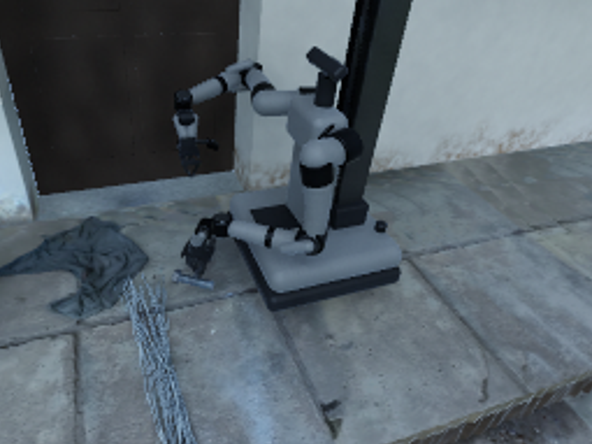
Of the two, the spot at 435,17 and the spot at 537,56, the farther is the spot at 537,56.
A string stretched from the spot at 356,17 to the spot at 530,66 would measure 1.47 m.
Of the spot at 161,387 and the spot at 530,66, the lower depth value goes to the spot at 161,387.
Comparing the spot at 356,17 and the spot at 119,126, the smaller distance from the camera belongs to the spot at 356,17.
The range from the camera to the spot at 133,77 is 1.73 m.
